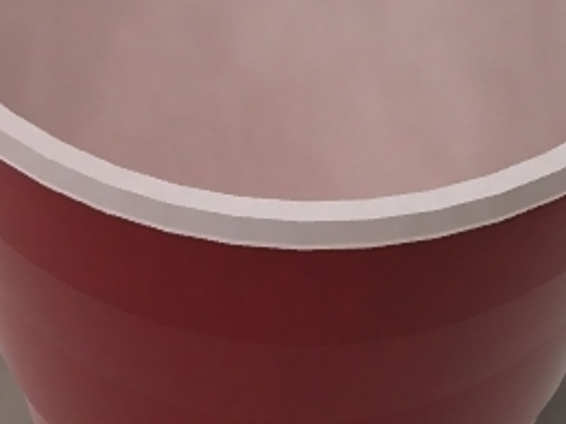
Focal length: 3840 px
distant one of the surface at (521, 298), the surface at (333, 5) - the surface at (333, 5)
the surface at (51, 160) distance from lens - 34.4 centimetres
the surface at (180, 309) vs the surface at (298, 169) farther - the surface at (298, 169)
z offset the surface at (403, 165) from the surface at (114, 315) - 9.0 centimetres
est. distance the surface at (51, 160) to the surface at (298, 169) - 12.6 centimetres
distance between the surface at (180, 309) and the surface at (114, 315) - 1.2 centimetres
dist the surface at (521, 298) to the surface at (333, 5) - 8.2 centimetres
